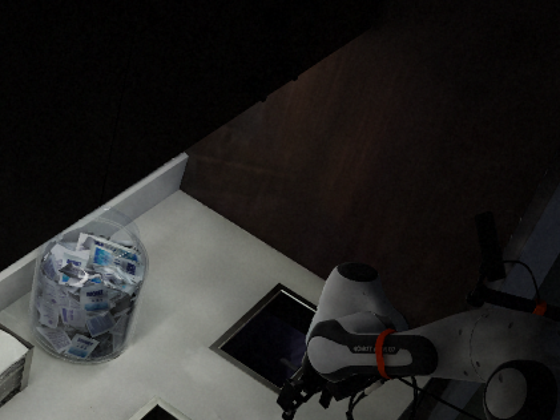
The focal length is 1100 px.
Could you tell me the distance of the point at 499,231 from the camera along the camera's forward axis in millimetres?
2206

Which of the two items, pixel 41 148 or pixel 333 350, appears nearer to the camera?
pixel 41 148

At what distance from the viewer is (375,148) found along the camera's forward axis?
2276 millimetres

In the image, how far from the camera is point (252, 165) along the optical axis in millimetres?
2466

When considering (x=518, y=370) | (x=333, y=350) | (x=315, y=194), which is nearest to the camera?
(x=518, y=370)

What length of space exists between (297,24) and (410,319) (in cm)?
84.2

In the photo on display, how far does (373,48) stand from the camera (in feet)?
7.166

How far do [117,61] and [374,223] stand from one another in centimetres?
109.0

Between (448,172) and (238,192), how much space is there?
528mm

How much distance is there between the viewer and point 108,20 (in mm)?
1298

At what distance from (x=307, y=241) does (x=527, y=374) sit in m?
1.087

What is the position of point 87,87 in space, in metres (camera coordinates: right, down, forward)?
(-0.235, -0.150, 1.333)

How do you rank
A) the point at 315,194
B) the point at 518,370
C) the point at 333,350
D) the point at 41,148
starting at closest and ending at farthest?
the point at 41,148
the point at 518,370
the point at 333,350
the point at 315,194

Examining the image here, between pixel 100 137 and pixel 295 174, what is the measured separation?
1.019 m

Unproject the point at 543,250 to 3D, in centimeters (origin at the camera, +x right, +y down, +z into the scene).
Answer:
(63.3, 10.0, 270.1)

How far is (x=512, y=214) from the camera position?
217.5cm

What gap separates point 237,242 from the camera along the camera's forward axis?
2.520 meters

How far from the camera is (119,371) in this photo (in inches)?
83.29

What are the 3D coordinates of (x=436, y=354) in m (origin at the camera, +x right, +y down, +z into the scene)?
(0.229, 0.211, 1.611)

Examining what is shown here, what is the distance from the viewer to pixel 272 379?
2.650 m

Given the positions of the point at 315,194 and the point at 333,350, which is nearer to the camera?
the point at 333,350

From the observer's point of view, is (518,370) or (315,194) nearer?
(518,370)

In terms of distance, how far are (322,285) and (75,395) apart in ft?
2.236
